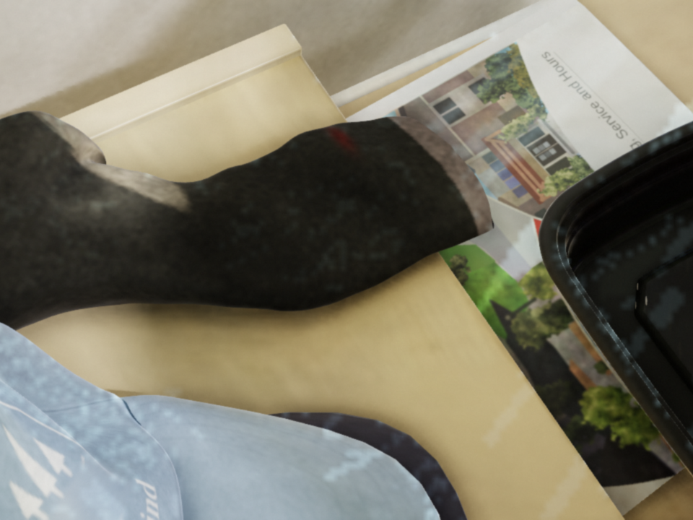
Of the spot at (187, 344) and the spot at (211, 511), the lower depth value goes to the spot at (211, 511).
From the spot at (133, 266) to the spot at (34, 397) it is 9 cm.
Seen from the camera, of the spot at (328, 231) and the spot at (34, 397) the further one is the spot at (328, 231).
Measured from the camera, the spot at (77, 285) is 42 cm away.
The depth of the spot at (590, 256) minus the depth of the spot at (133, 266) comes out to 9 cm.
